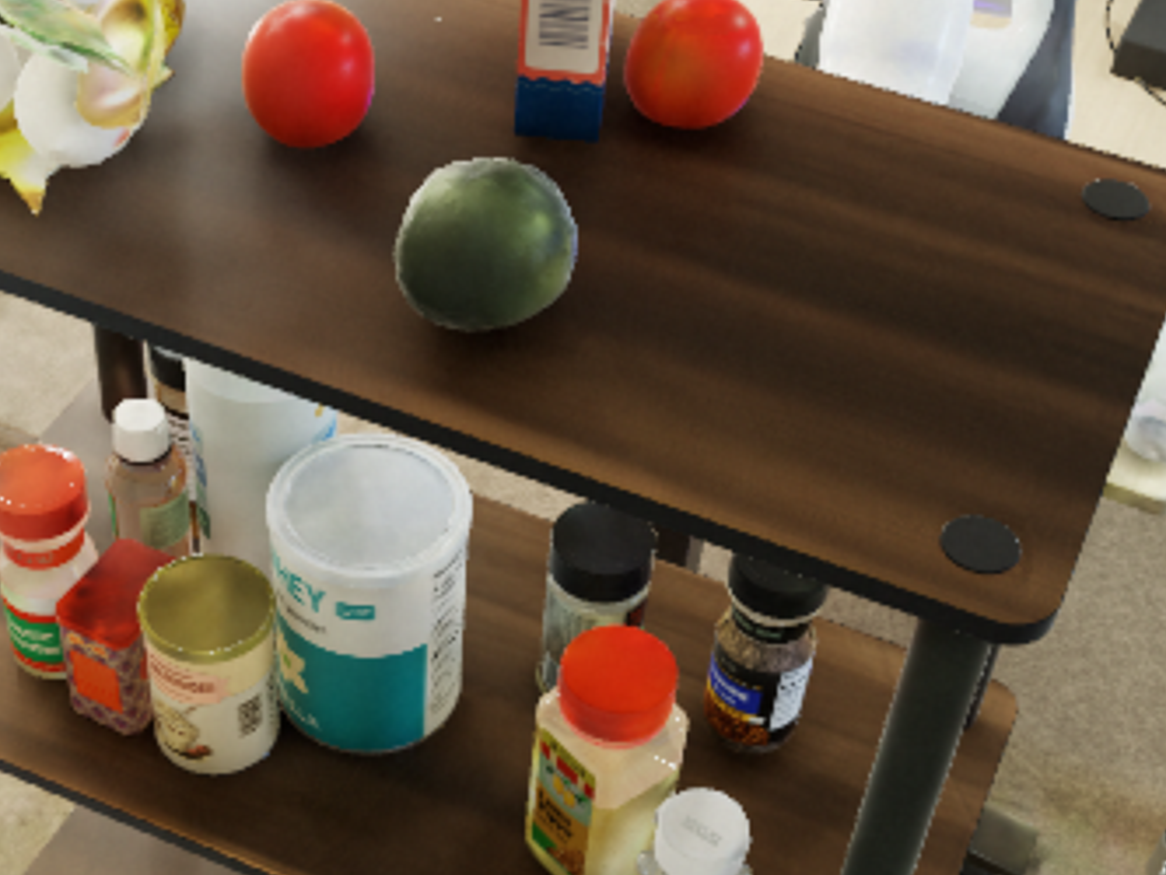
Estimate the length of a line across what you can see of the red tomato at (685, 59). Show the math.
Physical span ~ 5.9 cm
Endpoints: (626, 59), (763, 59)
Apparent span = 763 - 626 = 137 px
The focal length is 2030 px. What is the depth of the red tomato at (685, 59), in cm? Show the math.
Distance = focal length * physical span / apparent span = 2030 * 5.9 / 137 = 87.4 cm
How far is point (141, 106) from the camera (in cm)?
82.6
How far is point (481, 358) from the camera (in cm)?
78.2
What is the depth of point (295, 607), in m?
1.023
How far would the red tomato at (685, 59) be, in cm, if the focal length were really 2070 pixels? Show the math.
Distance = focal length * physical span / apparent span = 2070 * 5.9 / 137 = 89.1 cm
